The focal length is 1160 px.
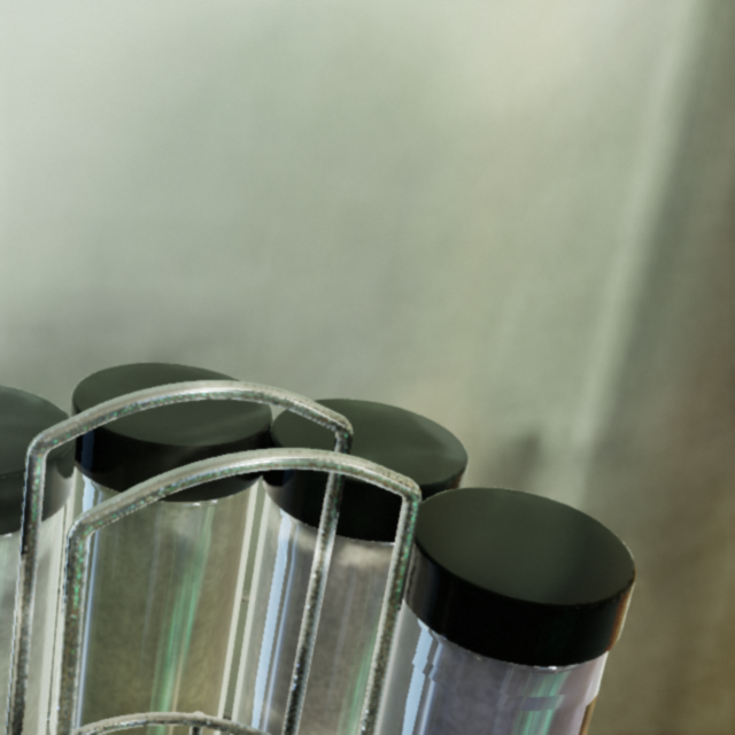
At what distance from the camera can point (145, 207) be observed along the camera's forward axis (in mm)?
330

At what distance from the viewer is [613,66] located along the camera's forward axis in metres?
0.392

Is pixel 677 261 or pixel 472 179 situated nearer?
pixel 472 179

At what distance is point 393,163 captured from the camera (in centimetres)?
36.4

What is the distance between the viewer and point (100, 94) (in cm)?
31.2

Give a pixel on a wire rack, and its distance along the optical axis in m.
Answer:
(28,565), 0.201 m

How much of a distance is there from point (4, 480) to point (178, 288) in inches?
5.42

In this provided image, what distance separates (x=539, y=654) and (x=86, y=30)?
199 millimetres

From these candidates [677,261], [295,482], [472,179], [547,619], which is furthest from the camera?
[677,261]

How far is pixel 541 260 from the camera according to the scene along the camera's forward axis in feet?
1.343

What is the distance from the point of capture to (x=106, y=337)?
339 millimetres

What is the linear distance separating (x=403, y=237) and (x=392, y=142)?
0.105ft

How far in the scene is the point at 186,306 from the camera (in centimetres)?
34.8

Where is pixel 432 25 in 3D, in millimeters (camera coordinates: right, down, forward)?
(20, -104, 353)

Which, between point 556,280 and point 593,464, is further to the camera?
point 593,464

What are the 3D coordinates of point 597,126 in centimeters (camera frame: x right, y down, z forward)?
(7.9, -8.3, 39.9)

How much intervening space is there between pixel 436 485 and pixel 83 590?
8.7 centimetres

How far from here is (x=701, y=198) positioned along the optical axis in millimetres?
436
